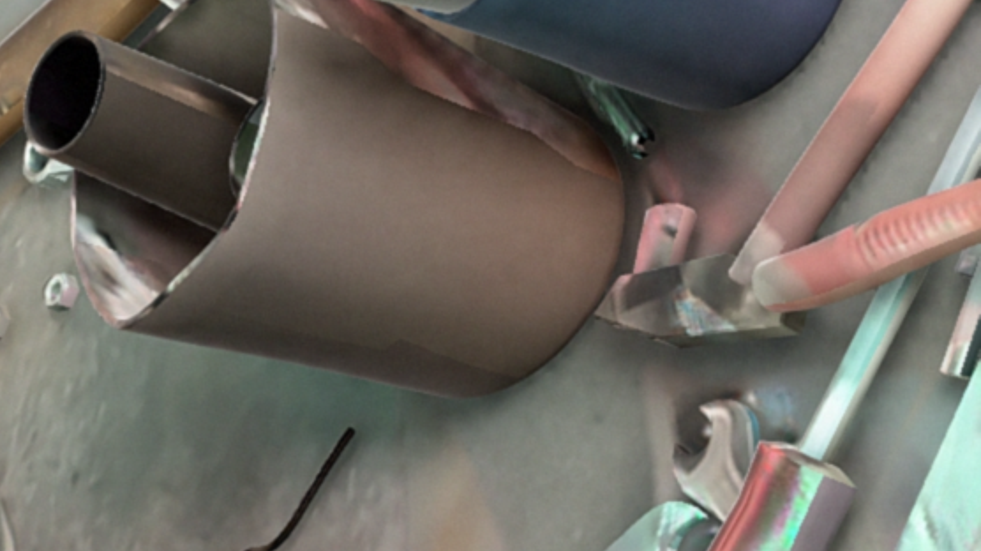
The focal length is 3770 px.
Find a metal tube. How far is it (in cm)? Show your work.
Location: (129, 115)
Opposite edges: (113, 185), (167, 63)
Size in pixels = √((167 - 113)² + (185 - 63)²) = 133 px
True size ≈ 3.9 cm
Distance from the camera = focal length · true size / size in pixels = 3770 · 3.9 / 133 = 110.5 cm
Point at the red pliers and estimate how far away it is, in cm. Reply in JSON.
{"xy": [877, 242], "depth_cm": 100.0}
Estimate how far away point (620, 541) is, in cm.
108.6
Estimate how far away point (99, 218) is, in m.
1.117
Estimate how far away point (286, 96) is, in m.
1.055
